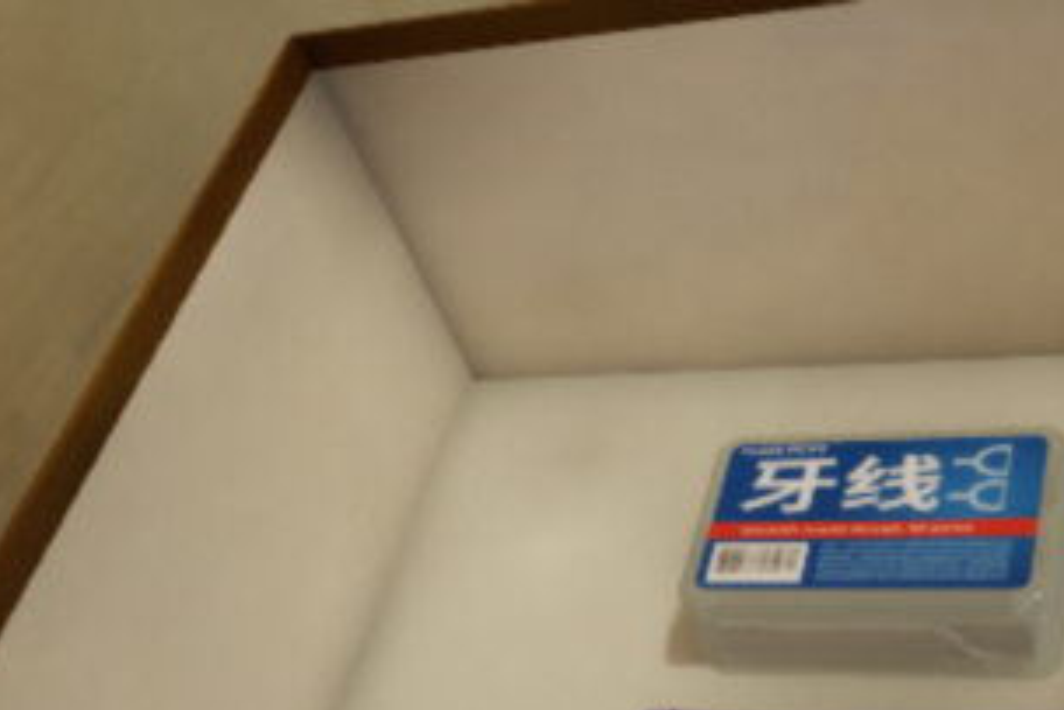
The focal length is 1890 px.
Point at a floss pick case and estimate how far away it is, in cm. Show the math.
Pixel: (761, 596)
Endpoints: (880, 433), (880, 677)
Span in the image = 677 − 433 = 244 px
Real span ≈ 5.9 cm
Depth = focal length × real span ÷ span in the image = 1890 × 5.9 ÷ 244 = 45.7 cm
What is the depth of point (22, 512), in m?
0.373
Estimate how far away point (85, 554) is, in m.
0.392
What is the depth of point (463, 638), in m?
0.490
